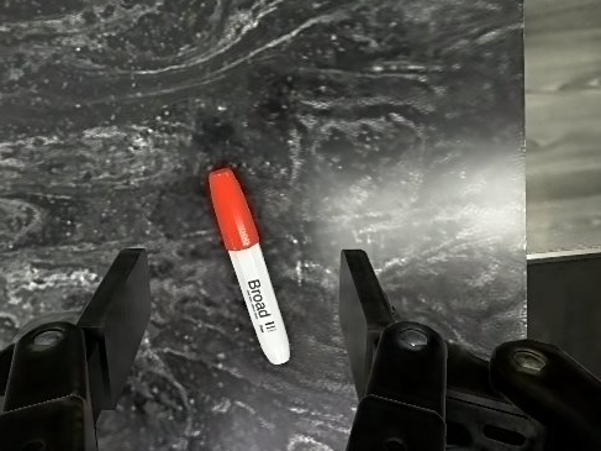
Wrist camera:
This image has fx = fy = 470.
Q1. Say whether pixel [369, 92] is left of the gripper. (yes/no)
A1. no

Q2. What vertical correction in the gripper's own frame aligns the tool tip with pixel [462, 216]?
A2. down: 4.7 cm

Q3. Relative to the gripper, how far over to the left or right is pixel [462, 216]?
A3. right: 12.9 cm

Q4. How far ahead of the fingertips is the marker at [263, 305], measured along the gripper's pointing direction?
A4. 14.5 cm

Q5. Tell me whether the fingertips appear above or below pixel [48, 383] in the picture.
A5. above

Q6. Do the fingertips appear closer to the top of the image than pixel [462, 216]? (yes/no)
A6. no

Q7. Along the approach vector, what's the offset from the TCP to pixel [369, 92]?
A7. 16.3 cm

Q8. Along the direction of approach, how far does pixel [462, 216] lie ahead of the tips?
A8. 15.6 cm

